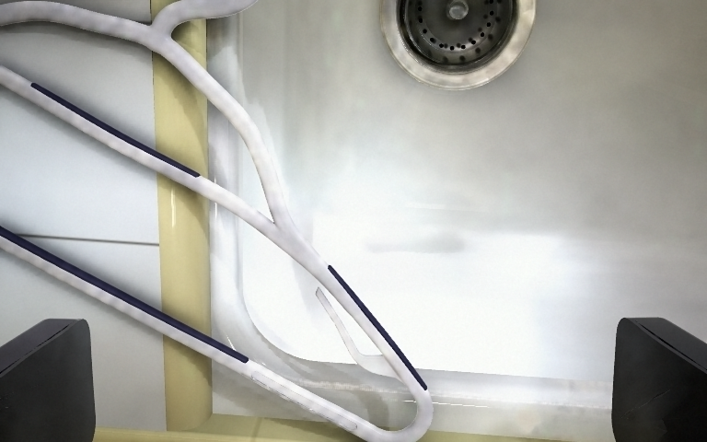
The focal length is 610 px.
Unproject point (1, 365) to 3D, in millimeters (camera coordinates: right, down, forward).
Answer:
(-44, 18, 77)

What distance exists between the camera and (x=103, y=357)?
335 mm

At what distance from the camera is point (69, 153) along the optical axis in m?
0.305

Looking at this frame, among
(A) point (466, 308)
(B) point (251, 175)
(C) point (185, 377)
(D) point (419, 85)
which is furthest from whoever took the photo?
(D) point (419, 85)

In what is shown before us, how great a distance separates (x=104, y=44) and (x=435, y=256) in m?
0.287

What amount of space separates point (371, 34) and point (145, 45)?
0.214 m

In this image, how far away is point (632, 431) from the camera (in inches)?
3.66

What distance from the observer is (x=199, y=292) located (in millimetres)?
330

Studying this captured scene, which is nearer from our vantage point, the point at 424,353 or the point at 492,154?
the point at 424,353

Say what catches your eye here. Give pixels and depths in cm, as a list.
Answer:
- white hanger (47,12): 28.0 cm

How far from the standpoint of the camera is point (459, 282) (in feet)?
1.520

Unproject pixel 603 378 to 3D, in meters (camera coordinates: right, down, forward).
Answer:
(0.150, 0.095, 0.366)

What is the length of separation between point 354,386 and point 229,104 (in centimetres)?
17.7

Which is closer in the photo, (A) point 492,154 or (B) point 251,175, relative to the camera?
(B) point 251,175

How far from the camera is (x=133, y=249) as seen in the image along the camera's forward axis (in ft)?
1.039

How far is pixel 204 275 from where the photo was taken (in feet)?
1.089

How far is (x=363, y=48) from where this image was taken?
0.458 metres

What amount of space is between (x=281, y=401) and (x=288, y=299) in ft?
0.238
